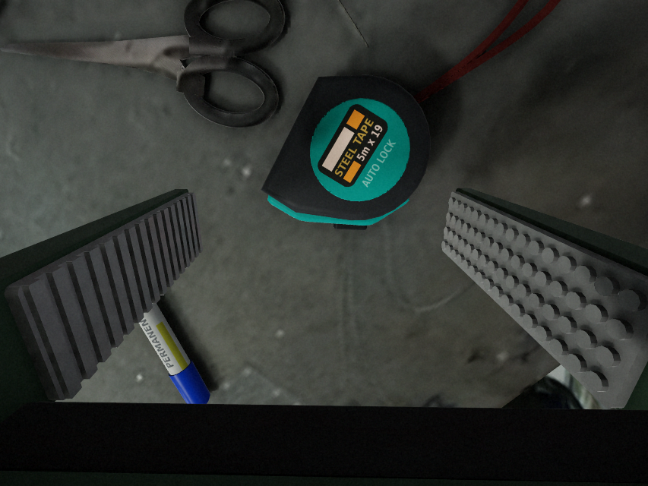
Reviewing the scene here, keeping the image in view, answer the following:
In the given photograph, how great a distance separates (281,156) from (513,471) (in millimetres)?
150

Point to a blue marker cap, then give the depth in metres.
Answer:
(191,394), 0.214 metres

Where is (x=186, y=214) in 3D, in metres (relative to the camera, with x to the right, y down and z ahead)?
(-0.044, -0.009, 0.094)

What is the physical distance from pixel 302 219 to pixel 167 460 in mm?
148

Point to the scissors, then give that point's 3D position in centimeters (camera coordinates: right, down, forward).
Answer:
[156, 53], at (-9.7, -11.0, 16.8)

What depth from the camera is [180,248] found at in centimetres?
9.0

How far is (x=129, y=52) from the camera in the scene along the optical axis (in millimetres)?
168

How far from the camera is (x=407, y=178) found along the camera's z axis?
0.505 feet

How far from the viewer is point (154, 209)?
8.0cm

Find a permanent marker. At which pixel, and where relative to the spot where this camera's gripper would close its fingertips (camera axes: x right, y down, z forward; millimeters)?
(174,358), offset (-105, 95, 87)

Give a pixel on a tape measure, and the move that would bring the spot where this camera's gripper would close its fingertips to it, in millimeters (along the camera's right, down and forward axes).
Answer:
[333, 171], offset (6, -24, 32)

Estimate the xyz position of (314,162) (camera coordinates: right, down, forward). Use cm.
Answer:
(-0.5, -4.1, 15.2)

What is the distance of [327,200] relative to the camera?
15.8 cm

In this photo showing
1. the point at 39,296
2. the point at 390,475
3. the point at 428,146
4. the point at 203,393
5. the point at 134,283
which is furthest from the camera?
the point at 203,393

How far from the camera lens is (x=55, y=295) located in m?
0.046

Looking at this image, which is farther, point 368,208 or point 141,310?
point 368,208

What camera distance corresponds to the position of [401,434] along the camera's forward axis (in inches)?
0.86

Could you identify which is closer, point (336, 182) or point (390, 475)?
point (390, 475)

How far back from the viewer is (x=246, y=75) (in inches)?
6.56

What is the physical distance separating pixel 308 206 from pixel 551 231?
11.0 cm
